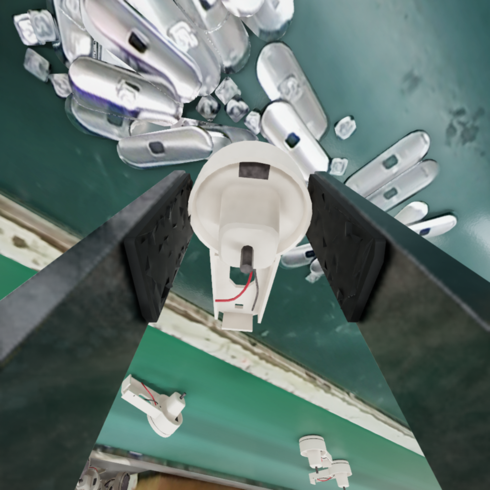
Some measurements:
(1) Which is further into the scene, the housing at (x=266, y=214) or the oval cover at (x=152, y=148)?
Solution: The oval cover
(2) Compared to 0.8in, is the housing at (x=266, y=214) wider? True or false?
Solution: True
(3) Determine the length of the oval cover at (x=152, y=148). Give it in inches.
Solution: Approx. 2in
